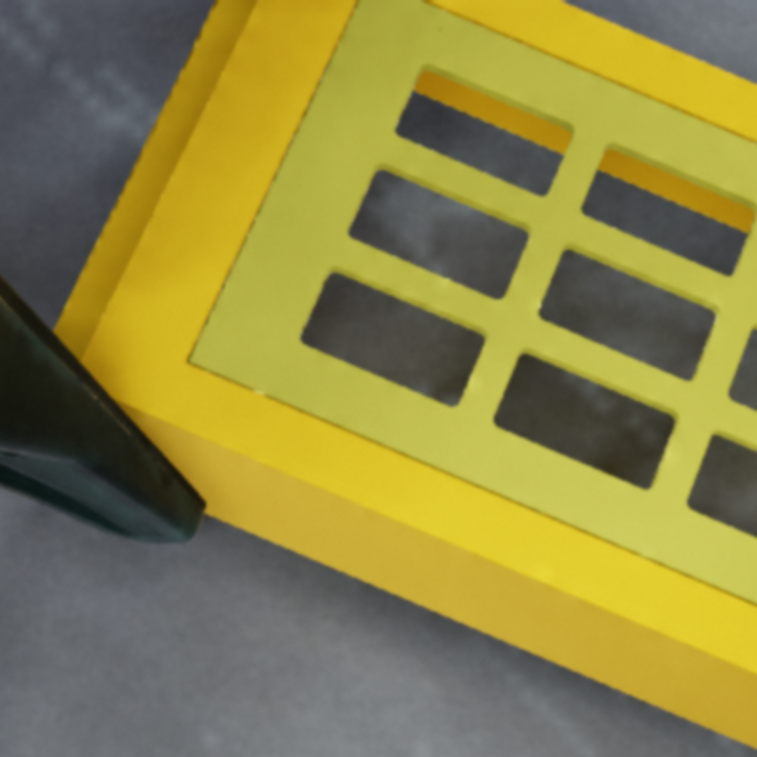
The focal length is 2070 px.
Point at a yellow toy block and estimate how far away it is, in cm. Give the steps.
Position in the image: (650, 576)
Endpoints: (449, 616), (688, 54)
Span in pixels = √((688 - 449)² + (616 - 54)²) = 611 px
Real span ≈ 6.9 cm
Distance from the camera = focal length · real span / span in pixels = 2070 · 6.9 / 611 = 23.4 cm
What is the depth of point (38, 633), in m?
0.26
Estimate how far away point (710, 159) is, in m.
0.23
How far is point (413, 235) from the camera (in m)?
0.28
